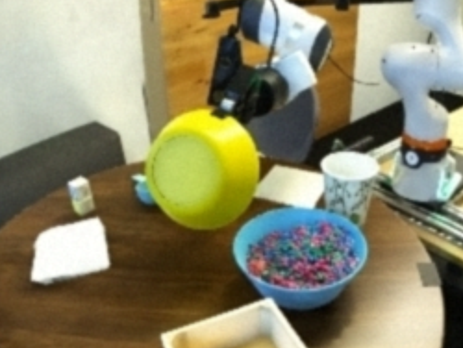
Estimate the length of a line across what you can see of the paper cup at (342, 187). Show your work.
Physical size ≈ 7.2 cm
Opposite edges: (324, 182), (370, 195)
Apparent size = √((370 - 324)² + (195 - 182)²) = 48 px
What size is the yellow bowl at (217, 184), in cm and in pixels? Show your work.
Physical size ≈ 15.8 cm
Opposite edges: (163, 210), (244, 129)
Apparent size = √((244 - 163)² + (210 - 129)²) = 115 px
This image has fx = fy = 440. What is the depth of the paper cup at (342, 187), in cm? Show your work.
Depth = focal length × physical size / apparent size = 440 × 7.2 / 48 = 66.0 cm
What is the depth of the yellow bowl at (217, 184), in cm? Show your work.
Depth = focal length × physical size / apparent size = 440 × 15.8 / 115 = 60.5 cm
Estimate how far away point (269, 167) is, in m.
0.897
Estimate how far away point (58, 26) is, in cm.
165.4
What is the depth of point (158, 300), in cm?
57.3
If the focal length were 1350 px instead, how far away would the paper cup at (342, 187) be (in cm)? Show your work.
Depth = focal length × physical size / apparent size = 1350 × 7.2 / 48 = 202.5 cm
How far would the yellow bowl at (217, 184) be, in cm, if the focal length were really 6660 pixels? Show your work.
Depth = focal length × physical size / apparent size = 6660 × 15.8 / 115 = 915.0 cm
